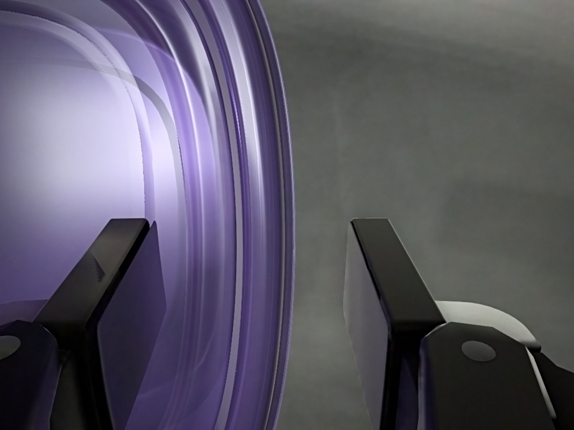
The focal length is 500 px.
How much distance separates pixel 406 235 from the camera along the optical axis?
16.5 centimetres

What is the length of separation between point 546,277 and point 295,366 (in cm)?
8.8

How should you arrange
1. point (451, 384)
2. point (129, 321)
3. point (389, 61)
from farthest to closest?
point (389, 61)
point (129, 321)
point (451, 384)

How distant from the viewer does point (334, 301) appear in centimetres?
16.7

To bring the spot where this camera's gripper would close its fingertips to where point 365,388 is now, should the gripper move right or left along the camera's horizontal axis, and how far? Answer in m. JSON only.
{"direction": "right", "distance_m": 0.019}

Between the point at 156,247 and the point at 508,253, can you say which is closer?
the point at 156,247

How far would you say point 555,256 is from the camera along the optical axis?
166 mm

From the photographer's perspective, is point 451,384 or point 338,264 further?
point 338,264

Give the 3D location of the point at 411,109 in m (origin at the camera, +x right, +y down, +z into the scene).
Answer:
(0.040, -0.034, 0.161)

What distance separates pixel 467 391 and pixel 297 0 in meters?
0.139

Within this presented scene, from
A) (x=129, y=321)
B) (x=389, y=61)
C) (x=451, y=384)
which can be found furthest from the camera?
(x=389, y=61)

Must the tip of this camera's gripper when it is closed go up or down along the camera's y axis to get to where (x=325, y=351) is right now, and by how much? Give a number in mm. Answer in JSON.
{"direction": "down", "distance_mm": 37}

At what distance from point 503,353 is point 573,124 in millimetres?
136

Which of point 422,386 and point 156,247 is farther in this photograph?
point 156,247

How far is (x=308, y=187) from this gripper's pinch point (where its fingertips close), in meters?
0.067

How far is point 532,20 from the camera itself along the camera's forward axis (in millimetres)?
158

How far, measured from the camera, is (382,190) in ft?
0.535

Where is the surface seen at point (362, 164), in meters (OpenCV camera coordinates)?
(0.025, -0.017, 0.162)

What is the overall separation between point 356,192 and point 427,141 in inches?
1.10

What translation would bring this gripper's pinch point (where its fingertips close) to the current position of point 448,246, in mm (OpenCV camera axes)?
(60, 1, 65)

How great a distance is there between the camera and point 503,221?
0.540 feet

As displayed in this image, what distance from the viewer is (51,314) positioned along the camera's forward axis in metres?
0.062

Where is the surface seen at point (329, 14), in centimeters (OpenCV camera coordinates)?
(1.3, -6.3, 15.7)

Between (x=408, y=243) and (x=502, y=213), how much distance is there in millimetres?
32

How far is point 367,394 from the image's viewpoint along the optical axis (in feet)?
0.250

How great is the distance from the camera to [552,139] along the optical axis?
16.2cm
